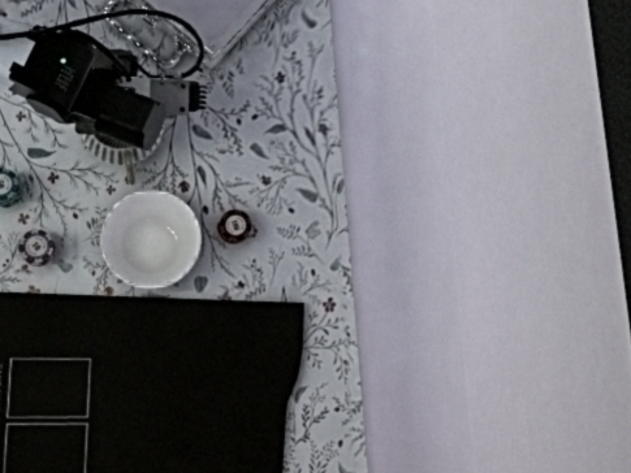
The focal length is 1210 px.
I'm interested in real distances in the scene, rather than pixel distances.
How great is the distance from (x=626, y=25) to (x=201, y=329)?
1.371 meters

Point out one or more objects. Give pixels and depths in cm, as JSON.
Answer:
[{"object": "white bowl", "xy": [154, 257], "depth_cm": 154.0}]

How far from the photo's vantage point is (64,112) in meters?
1.276

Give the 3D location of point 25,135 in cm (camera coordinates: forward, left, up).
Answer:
(154.6, 36.9, 12.9)

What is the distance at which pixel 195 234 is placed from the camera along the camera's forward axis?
1.513 m

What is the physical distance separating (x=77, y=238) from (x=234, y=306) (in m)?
0.216

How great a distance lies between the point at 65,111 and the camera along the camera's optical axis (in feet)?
4.157

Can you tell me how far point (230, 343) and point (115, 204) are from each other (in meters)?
0.230

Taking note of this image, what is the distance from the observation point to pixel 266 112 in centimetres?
159.1

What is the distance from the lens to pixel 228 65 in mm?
1593

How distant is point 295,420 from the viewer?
153.9 centimetres

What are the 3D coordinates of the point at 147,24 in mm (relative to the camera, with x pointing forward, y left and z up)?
(1587, 222, 281)

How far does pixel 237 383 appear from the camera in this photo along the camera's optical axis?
153.1cm

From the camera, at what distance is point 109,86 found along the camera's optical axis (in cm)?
129.5

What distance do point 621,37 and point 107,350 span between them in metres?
1.440
